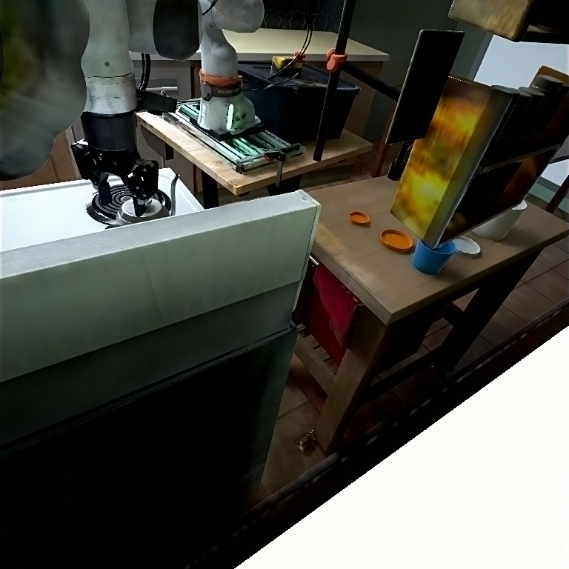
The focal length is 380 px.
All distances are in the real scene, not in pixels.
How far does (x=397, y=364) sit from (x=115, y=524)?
1.344m

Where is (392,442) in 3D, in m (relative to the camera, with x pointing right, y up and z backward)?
(0.431, -0.632, -1.512)

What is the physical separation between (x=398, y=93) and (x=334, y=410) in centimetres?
99.9

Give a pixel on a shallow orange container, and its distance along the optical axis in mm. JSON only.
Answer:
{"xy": [392, 241], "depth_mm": 1039}

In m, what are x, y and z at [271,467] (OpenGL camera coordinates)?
(-0.047, -0.664, -1.377)

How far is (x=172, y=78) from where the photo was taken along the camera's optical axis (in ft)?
6.357

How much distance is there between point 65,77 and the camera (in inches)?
9.60

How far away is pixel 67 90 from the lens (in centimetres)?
24.9

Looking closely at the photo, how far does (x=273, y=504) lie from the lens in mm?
1232

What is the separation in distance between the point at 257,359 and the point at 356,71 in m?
0.893

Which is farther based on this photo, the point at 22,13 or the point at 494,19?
the point at 494,19

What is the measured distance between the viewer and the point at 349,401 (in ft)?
3.872

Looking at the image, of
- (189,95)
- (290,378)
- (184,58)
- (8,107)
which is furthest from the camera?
(189,95)

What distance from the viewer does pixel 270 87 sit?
1.241m

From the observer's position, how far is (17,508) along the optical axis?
1.944ft

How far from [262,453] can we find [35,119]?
1031 millimetres

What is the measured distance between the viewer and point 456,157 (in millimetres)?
549
